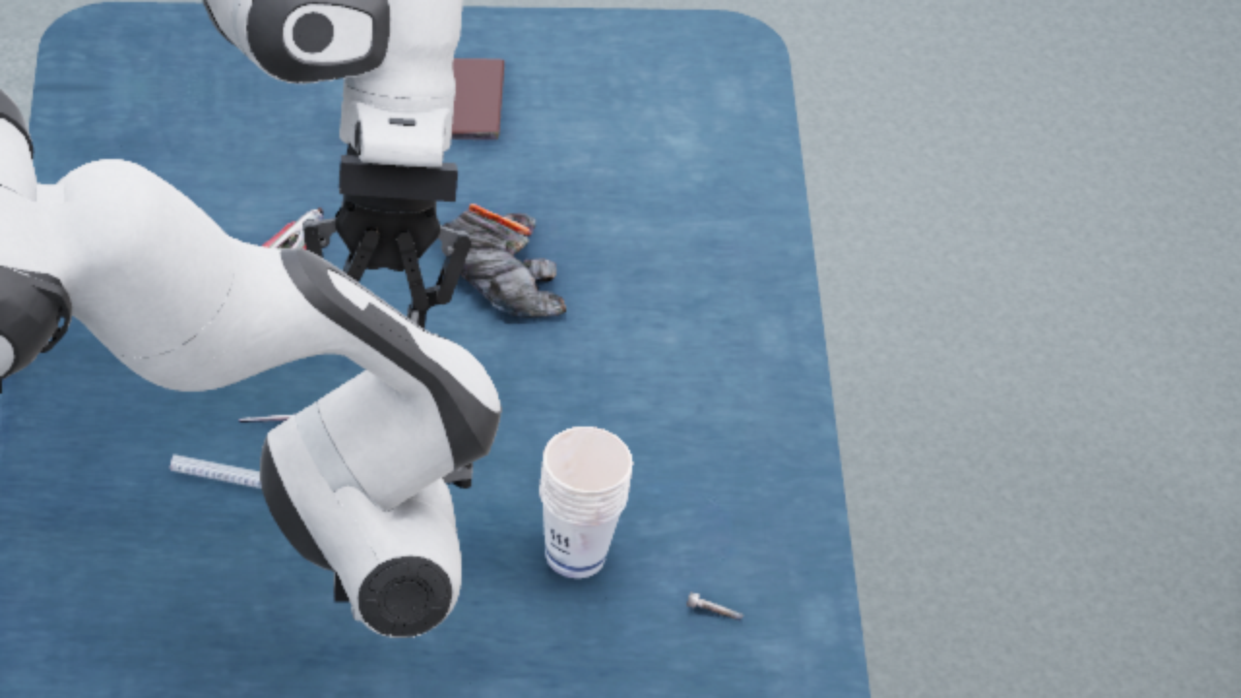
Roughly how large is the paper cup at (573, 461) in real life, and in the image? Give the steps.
True size ≈ 7.4 cm
Opposite edges: (542, 461), (631, 461)
Size in pixels = 631 − 542 = 89 px
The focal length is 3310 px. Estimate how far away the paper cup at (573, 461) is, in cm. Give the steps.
Distance = focal length × true size ÷ size in pixels = 3310 × 7.4 ÷ 89 = 275.2 cm
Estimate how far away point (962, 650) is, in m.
3.785
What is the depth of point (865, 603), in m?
3.819
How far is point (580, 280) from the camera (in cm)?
308.7
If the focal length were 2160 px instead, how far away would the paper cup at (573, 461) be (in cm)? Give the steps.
Distance = focal length × true size ÷ size in pixels = 2160 × 7.4 ÷ 89 = 179.6 cm
